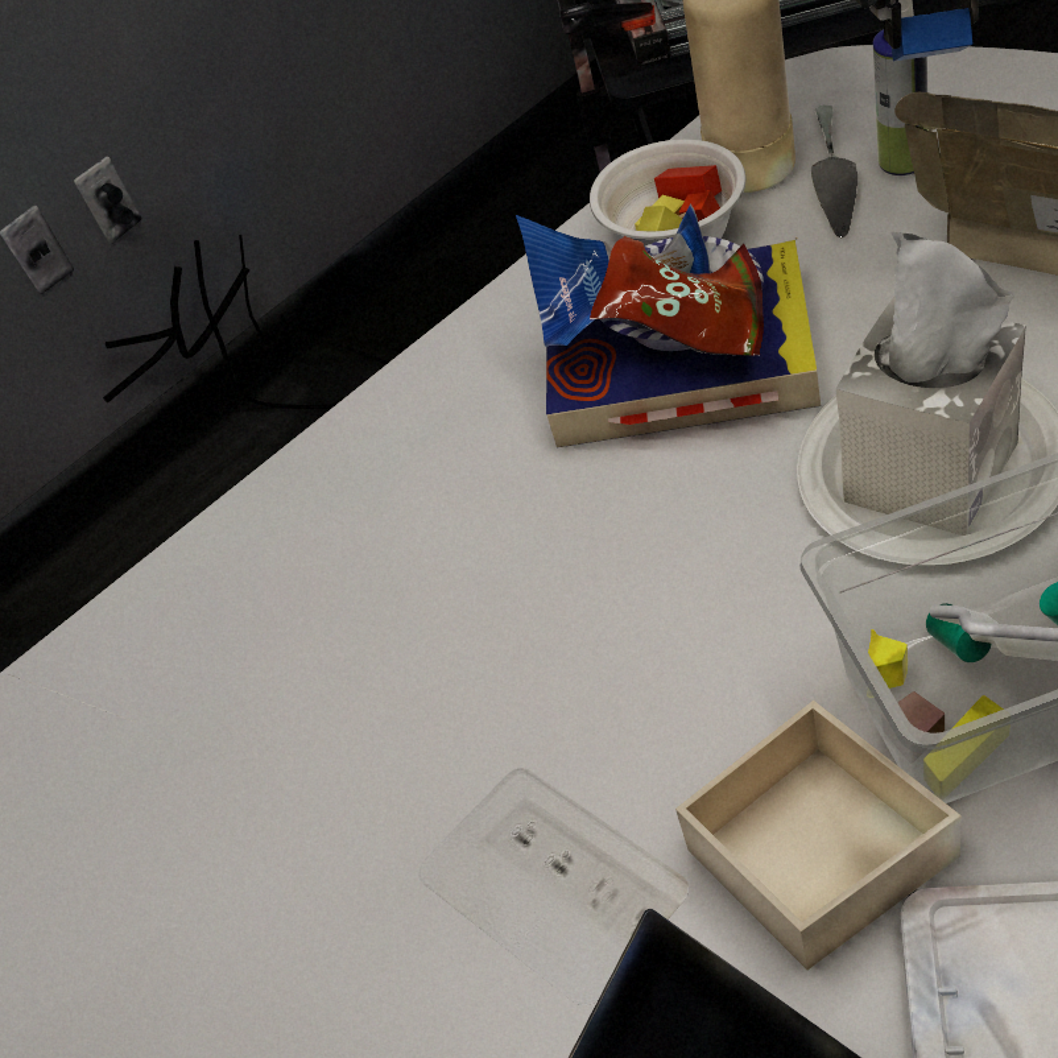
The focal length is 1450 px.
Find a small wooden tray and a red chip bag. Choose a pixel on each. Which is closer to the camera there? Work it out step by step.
Small wooden tray: at (837, 814), depth ≈ 103.8 cm
Red chip bag: at (716, 319), depth ≈ 121.5 cm
Comparison: 103.8 < 121.5
Closer to the camera: small wooden tray
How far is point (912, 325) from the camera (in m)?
1.08
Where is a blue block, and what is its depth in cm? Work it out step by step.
Location: (938, 25)
Opposite edges: (901, 39), (970, 28)
Size in the image = √((970 - 901)² + (39 - 28)²) = 70 px
Physical size ≈ 5.9 cm
Depth = focal length · physical size / size in the image = 1450 · 5.9 / 70 = 122.2 cm
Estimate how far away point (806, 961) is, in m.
0.96
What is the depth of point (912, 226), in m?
1.42
